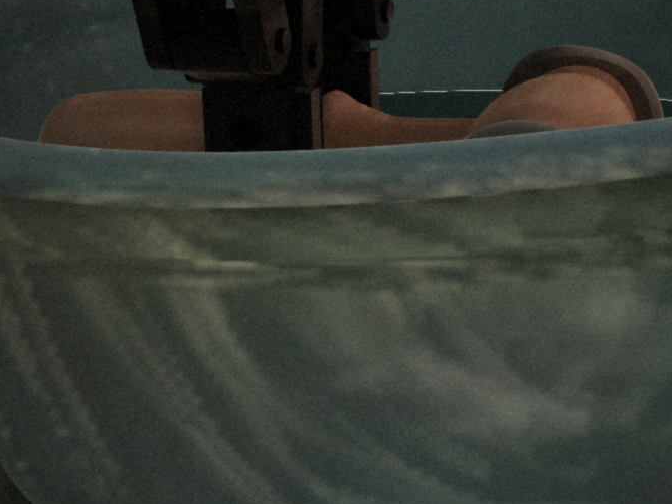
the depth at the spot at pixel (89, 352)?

47.1 cm

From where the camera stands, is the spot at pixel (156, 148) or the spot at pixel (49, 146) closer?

The spot at pixel (49, 146)

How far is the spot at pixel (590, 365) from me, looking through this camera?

45.3 cm

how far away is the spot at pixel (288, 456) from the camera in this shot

46.2 cm

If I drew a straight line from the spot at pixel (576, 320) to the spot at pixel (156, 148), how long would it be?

11.0 cm

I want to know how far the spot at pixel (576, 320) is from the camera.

44.9 cm

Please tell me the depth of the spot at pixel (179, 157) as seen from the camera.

42.9 cm

